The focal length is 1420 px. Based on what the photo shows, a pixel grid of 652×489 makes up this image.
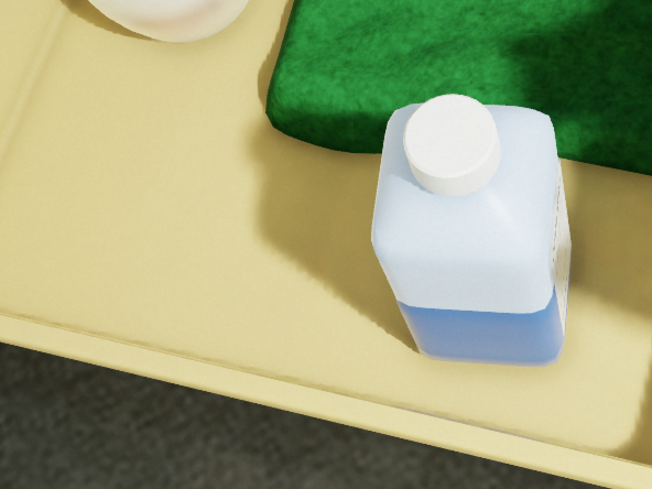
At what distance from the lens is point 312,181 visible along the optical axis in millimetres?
686

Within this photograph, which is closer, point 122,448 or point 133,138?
point 122,448

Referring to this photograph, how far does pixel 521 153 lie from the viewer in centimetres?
51.7

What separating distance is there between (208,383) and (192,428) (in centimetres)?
7.1

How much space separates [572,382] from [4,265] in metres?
0.279

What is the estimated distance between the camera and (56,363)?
26.79 inches

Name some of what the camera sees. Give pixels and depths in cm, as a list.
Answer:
- white cap (460,126): 49.7 cm

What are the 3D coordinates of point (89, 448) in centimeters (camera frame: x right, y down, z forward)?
(-10.6, 9.2, 66.1)

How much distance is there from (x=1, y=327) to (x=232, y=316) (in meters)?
0.106

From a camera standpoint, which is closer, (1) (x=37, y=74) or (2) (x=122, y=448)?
(2) (x=122, y=448)

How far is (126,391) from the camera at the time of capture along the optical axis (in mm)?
668

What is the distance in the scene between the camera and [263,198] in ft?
2.258

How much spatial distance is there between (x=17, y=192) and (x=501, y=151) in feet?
0.975

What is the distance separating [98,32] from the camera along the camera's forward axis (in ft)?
2.447

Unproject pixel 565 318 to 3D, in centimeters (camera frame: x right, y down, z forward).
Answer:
(10.6, 3.3, 62.4)

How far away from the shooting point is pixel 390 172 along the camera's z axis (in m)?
0.528

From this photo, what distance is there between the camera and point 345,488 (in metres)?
0.628
